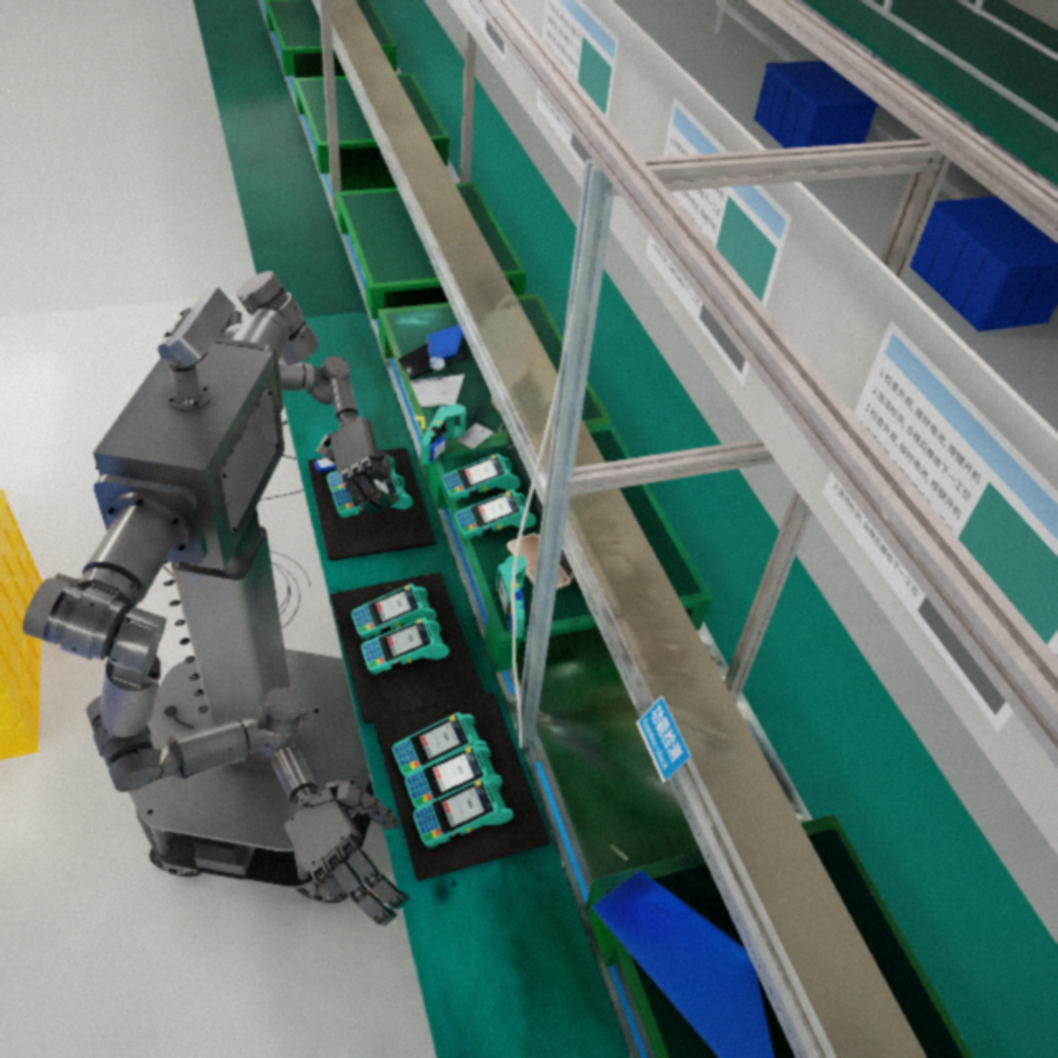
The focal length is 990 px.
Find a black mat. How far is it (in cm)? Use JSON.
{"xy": [445, 671], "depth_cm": 208.9}
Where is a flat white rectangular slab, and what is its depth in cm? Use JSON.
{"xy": [448, 387], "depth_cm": 260.1}
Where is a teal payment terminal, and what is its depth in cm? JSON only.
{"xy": [395, 605], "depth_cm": 214.7}
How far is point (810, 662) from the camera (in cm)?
220.0
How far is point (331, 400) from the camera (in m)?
2.35
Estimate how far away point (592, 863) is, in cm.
182.9
